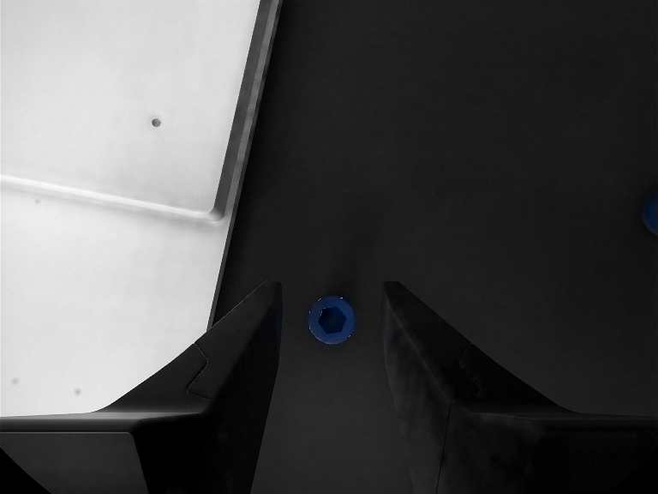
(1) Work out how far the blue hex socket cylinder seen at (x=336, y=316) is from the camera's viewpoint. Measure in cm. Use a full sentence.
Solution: Along the camera's viewing axis, the blue hex socket cylinder seen at (x=336, y=316) is 13.1 cm out.
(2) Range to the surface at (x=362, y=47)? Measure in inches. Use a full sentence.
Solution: The camera sees the surface at (x=362, y=47) at a depth of 6.5 in.
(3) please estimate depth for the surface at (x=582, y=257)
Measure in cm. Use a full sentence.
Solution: Seen from the camera, the surface at (x=582, y=257) lies at a depth of 15.6 cm.
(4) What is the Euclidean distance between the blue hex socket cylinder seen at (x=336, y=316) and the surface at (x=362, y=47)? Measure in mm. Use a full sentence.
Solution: In the real scene, the blue hex socket cylinder seen at (x=336, y=316) and the surface at (x=362, y=47) are separated by 97 mm, point to point.
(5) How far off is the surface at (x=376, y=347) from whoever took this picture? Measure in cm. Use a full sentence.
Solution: Looking through the camera, the surface at (x=376, y=347) is about 15.3 cm away.
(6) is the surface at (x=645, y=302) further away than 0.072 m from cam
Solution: yep
